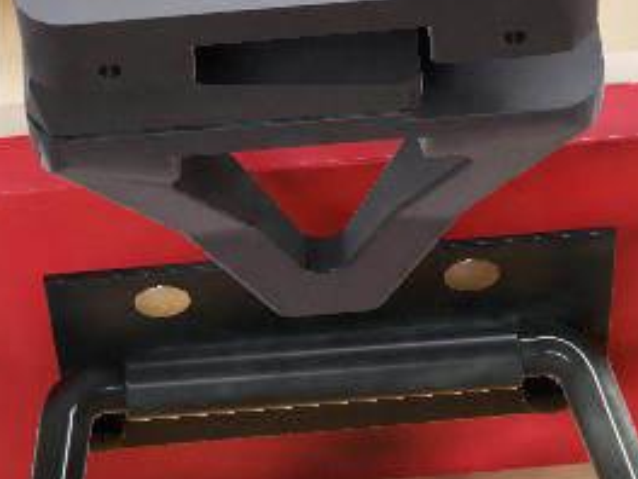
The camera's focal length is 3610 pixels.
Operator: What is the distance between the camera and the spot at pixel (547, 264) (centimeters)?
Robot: 51.6 centimetres
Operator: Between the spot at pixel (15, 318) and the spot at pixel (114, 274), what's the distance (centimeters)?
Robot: 1.9 centimetres
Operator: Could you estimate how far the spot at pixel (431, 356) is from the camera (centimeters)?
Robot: 52.2 centimetres
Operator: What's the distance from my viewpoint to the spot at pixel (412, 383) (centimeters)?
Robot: 52.3 centimetres
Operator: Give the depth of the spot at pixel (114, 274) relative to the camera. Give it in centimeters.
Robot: 50.9 centimetres
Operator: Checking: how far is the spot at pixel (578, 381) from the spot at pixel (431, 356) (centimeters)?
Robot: 2.2 centimetres
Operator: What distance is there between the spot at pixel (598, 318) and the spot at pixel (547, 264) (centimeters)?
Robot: 1.7 centimetres
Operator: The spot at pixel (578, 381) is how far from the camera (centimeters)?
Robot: 52.3 centimetres
